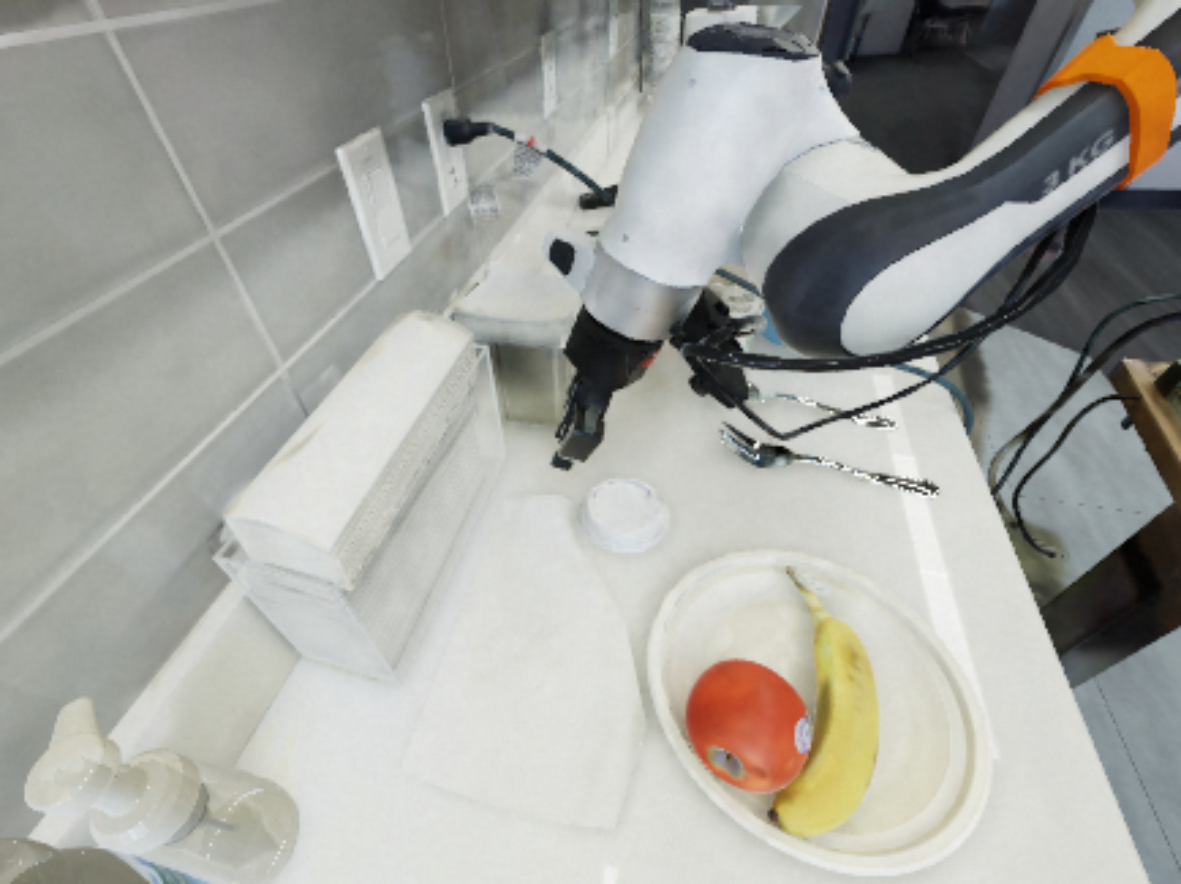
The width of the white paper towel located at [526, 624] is sixteen centimetres.
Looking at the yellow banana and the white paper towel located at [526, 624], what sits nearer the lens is the yellow banana.
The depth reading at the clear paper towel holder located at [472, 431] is forty-eight centimetres.
